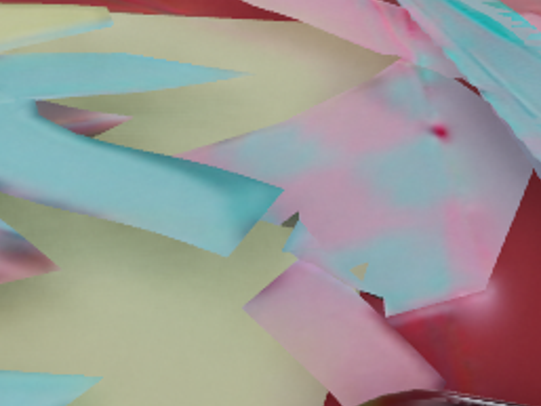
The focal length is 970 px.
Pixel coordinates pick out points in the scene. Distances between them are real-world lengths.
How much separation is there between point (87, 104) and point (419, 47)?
0.054 metres

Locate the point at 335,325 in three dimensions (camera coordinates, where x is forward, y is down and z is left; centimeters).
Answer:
(10.7, 1.4, -0.7)

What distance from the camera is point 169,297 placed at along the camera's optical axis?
0.117m

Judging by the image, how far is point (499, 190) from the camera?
12.5 cm

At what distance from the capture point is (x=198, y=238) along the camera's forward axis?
112 mm

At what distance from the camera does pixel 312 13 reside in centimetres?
17.0

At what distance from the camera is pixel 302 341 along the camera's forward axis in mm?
105

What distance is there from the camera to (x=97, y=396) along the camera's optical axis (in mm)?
104

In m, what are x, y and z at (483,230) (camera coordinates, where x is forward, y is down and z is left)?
(0.119, 0.003, -0.027)

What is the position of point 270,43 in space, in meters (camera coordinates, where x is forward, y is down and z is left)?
(0.171, -0.028, 0.000)

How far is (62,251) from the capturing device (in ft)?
0.417

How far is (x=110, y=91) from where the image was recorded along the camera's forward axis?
143 millimetres

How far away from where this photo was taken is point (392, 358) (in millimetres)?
101
